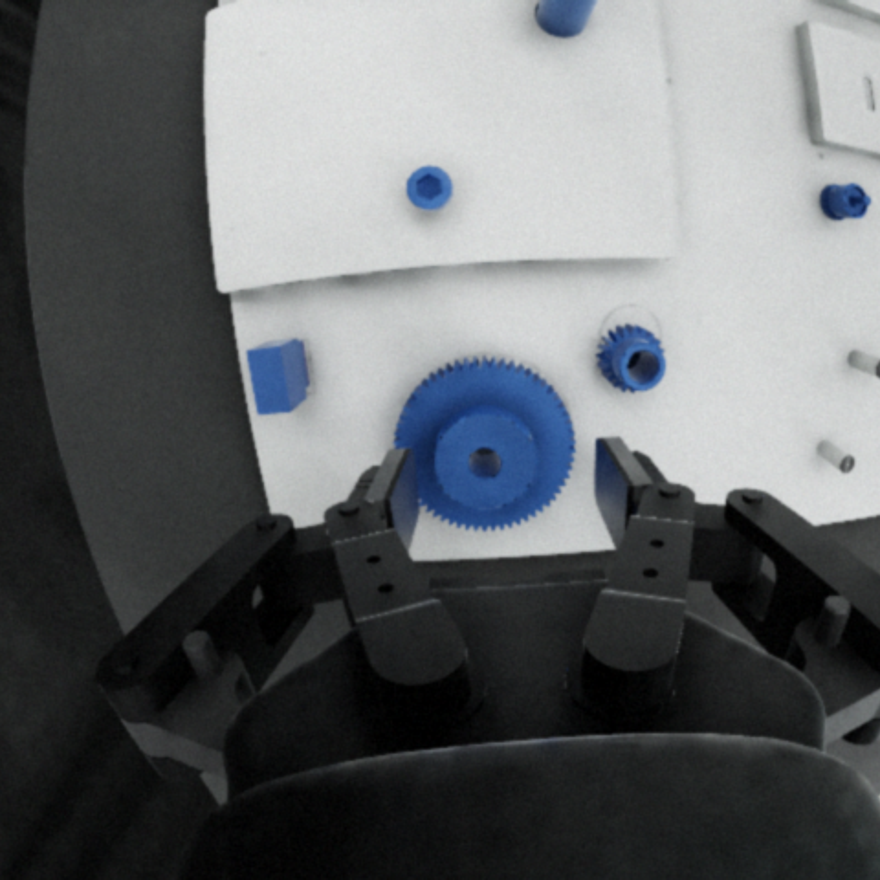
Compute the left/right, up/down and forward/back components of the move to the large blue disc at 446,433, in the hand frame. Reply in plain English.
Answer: Should be 1.9 cm to the left, 0.9 cm up and 1.2 cm forward.
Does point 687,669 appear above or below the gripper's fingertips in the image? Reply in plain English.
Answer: In the image, point 687,669 is below the gripper's fingertips.
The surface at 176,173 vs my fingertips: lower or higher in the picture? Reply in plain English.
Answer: In the picture, the surface at 176,173 appears higher than the fingertips.
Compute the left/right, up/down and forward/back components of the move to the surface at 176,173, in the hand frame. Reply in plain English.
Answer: Should be 12.4 cm to the left, 10.5 cm up and 3.9 cm forward.
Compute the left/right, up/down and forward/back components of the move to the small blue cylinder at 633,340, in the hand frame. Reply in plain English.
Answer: Should be 4.1 cm to the right, 3.9 cm up and 1.9 cm forward.
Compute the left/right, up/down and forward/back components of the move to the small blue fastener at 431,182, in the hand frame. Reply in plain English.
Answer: Should be 2.2 cm to the left, 8.6 cm up and 0.9 cm forward.
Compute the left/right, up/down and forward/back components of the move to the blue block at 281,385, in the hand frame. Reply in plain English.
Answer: Should be 6.9 cm to the left, 2.7 cm up and 0.6 cm forward.
